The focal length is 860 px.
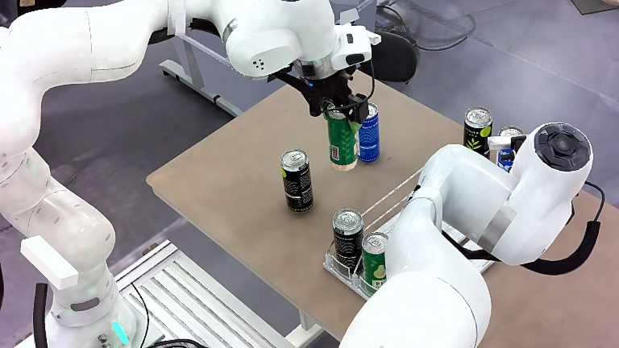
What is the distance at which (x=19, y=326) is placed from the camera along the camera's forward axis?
9.084ft

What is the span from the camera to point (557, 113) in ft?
10.720

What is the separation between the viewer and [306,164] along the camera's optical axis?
5.563ft

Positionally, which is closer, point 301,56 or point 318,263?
point 301,56

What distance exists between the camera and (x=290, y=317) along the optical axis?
8.843ft

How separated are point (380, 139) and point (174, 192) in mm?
470

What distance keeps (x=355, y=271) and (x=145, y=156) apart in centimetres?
188.2

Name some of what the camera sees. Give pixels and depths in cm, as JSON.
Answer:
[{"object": "green can", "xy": [337, 129], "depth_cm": 154.7}, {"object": "white can rack", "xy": [353, 280], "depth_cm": 160.2}, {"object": "black soda can", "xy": [345, 225], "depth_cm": 154.9}]

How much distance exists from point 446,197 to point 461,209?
0.026 metres

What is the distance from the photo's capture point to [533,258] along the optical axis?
1044mm

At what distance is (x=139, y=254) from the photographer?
294.8 centimetres

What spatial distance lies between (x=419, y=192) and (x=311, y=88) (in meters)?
0.495

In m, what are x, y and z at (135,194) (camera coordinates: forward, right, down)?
(3.162, -0.641, 0.076)

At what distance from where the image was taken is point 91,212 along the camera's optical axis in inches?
57.87

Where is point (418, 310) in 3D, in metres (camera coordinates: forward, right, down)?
(0.793, 0.101, 0.127)

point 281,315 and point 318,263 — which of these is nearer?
point 318,263

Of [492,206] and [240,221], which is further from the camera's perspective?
[240,221]

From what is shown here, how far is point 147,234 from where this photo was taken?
3.012 meters
